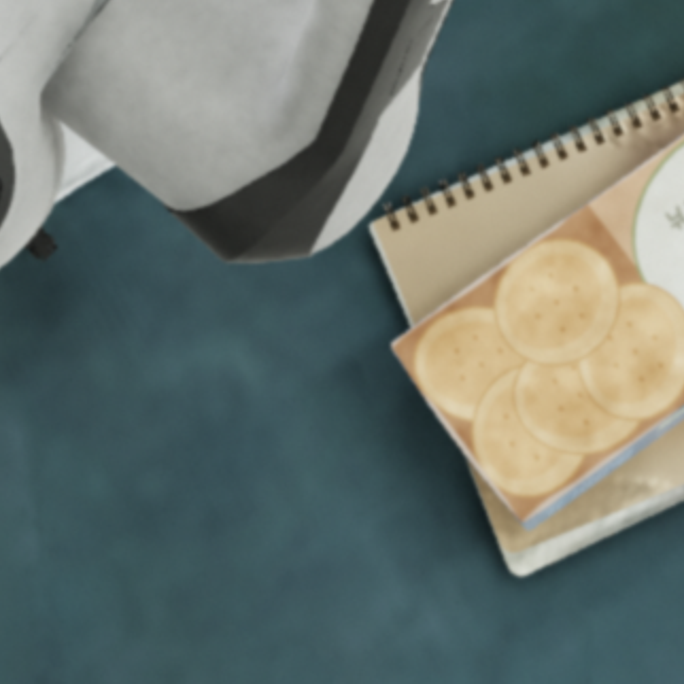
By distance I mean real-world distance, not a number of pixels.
- What's the straight distance from the spot at [544, 638] over to the spot at [98, 117]? Tell me briefly.
- About 0.37 metres.
- Let me know how far beyond the spot at [98, 117] the spot at [527, 313] sits along the viewing direction. Answer in a sentence.
- It's 0.22 metres farther away.
- Work out how far the spot at [651, 317] is from the camera's viewpoint. Tell me briefly.
- Depth: 1.45 metres.
- I want to know how far the spot at [483, 621] is from the camera. Tell me briefly.
- Somewhere near 1.50 metres.
- The spot at [527, 313] from the spot at [483, 621], distance? Tell me briefly.
- Just about 0.14 metres.
- camera to the spot at [103, 515] distance pls
Answer in a sentence.
- I'd estimate 1.52 metres.
- How far away does the spot at [544, 638] sit from the point where this was shot? Answer in a sentence.
- It's about 1.50 metres away.
